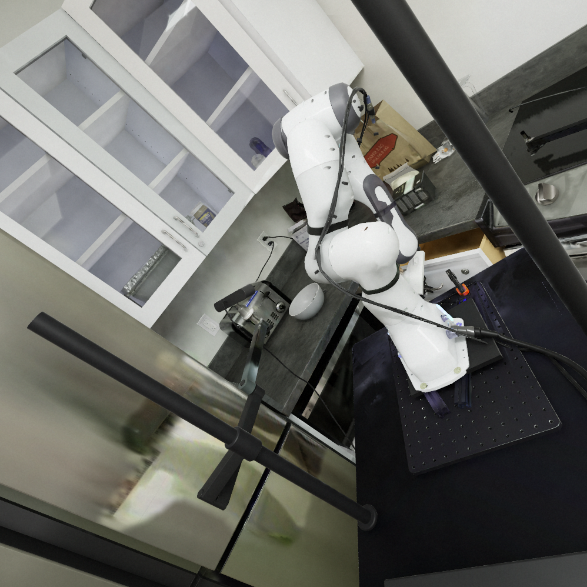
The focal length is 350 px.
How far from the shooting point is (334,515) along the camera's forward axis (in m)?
1.07

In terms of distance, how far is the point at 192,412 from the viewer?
573 mm

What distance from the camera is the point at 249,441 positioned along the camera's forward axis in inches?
24.17

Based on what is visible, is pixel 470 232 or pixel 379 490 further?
pixel 470 232

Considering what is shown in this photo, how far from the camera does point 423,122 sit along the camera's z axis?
1.57 m

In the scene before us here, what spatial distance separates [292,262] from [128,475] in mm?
1371

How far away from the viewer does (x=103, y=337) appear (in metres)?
0.81

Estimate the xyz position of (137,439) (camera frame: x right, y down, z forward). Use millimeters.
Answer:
(-364, 344, 806)

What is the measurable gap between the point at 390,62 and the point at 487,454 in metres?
1.48

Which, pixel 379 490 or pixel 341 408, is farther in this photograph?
pixel 341 408

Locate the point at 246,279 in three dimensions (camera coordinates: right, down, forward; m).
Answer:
(-0.247, -0.073, 1.828)

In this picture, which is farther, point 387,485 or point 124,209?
point 124,209

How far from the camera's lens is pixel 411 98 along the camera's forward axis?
4.982 feet

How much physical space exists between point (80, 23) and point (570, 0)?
5.121 ft

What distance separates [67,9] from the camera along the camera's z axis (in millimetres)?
1200

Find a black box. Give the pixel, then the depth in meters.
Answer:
(414, 197), 1.306 meters

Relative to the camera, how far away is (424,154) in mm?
1482

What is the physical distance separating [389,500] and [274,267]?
4.384ft
